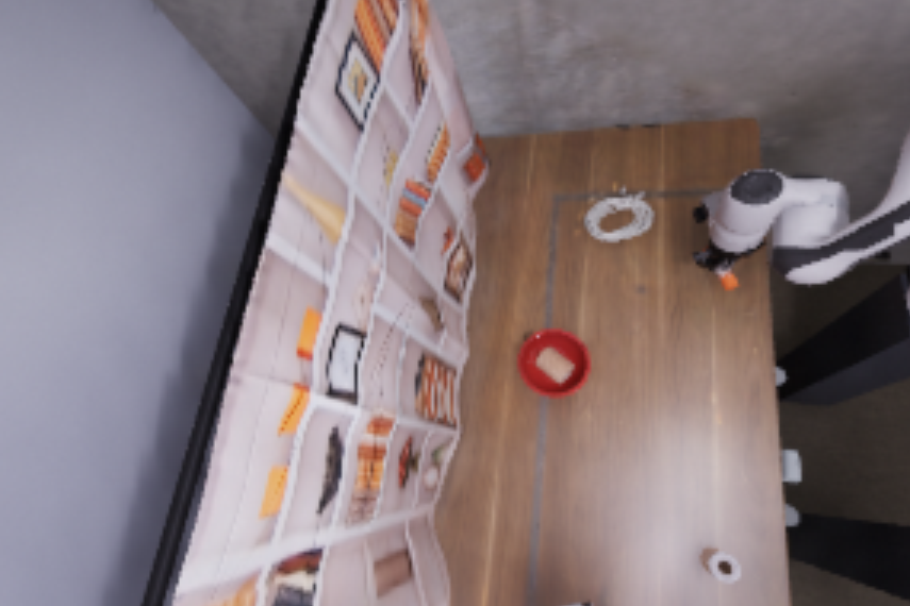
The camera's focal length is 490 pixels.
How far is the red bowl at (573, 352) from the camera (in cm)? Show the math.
Physical size ≈ 17.2 cm
Edges: (517, 363), (590, 363)
Size in the image = 590 - 517 = 73 px
Distance = focal length * physical size / size in the image = 490 * 17.2 / 73 = 115.5 cm
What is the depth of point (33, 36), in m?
1.12
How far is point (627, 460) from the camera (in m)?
1.10
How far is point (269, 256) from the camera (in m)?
0.57
